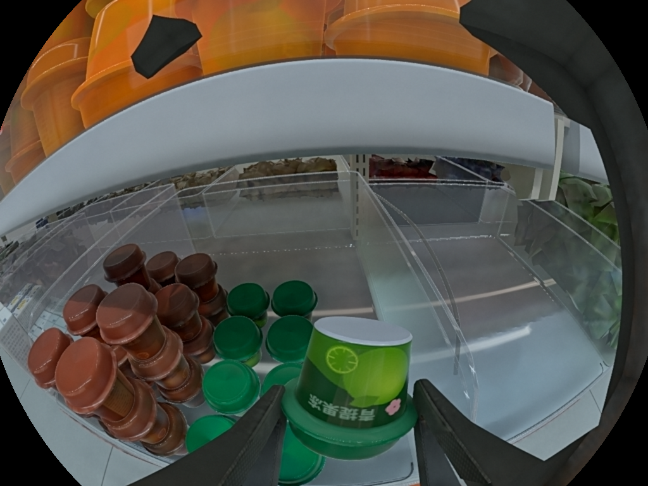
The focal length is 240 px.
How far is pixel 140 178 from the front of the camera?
4.6 centimetres

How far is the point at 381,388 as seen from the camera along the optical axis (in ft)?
0.219

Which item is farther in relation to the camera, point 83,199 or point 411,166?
point 411,166

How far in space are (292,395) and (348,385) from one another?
0.101ft

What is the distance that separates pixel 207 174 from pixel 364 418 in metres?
0.863

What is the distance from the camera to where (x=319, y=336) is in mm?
79

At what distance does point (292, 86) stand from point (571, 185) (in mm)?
463

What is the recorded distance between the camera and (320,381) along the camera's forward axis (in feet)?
0.235

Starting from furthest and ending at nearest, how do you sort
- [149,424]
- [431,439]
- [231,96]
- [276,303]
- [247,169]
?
[247,169]
[276,303]
[149,424]
[431,439]
[231,96]

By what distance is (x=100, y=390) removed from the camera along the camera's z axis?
7.5 centimetres

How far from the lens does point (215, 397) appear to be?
16.3 cm

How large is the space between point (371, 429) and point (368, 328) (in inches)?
1.61

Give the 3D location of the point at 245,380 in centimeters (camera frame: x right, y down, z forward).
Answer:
(-7.1, 12.4, 18.1)

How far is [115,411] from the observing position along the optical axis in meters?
0.084

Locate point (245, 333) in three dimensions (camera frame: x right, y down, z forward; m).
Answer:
(-0.083, 0.096, 0.229)

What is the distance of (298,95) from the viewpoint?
0.041 meters

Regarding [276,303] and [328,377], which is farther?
[276,303]

